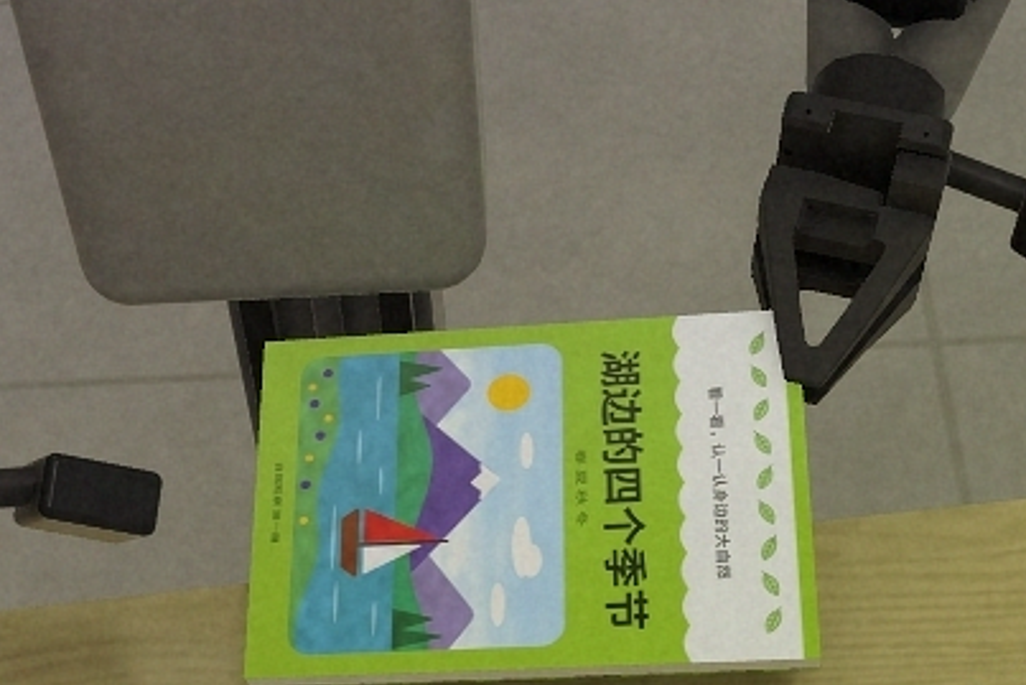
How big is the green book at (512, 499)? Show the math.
Real size ≈ 21.3 cm
Endpoints: (254, 509), (809, 489)
Size in the image = √((809 − 254)² + (509 − 489)²) = 555 px
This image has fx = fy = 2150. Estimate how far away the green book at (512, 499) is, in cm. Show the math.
Depth = focal length × real size ÷ size in the image = 2150 × 21.3 ÷ 555 = 82.5 cm
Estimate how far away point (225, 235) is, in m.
0.856
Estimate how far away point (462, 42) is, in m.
0.792
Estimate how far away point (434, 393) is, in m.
0.852
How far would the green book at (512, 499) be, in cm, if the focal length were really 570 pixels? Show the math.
Depth = focal length × real size ÷ size in the image = 570 × 21.3 ÷ 555 = 21.9 cm
